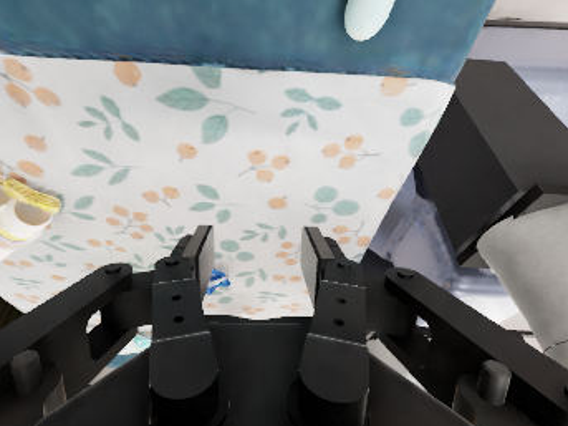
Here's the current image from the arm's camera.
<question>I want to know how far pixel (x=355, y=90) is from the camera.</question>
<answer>approximately 0.291 m</answer>
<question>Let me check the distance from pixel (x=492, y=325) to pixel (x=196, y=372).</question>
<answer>approximately 0.075 m</answer>
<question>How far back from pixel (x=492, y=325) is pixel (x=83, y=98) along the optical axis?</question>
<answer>approximately 0.194 m</answer>
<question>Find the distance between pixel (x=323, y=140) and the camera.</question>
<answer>approximately 0.335 m</answer>
